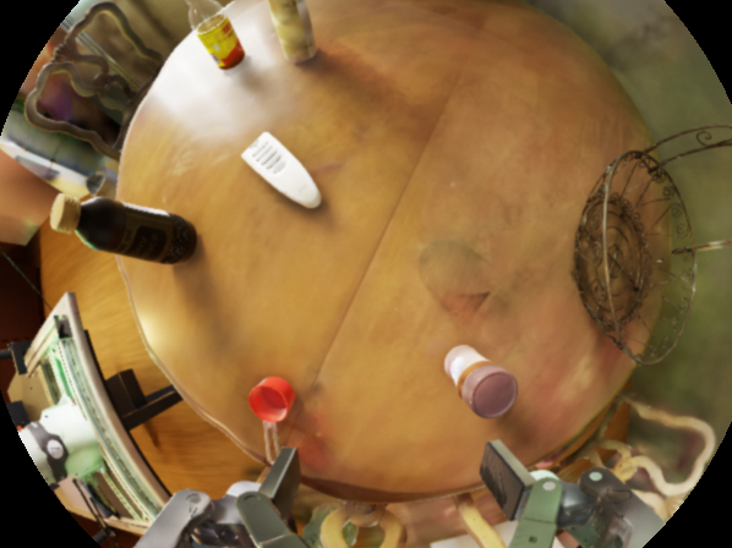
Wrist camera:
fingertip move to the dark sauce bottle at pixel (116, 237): 26.1 cm left, 12.4 cm up and 5.9 cm forward
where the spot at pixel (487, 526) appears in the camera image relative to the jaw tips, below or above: below
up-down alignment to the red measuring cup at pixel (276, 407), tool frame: 8.0 cm down
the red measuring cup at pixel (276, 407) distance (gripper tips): 25.7 cm
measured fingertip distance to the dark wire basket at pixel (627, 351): 30.8 cm
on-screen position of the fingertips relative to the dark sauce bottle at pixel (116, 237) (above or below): below
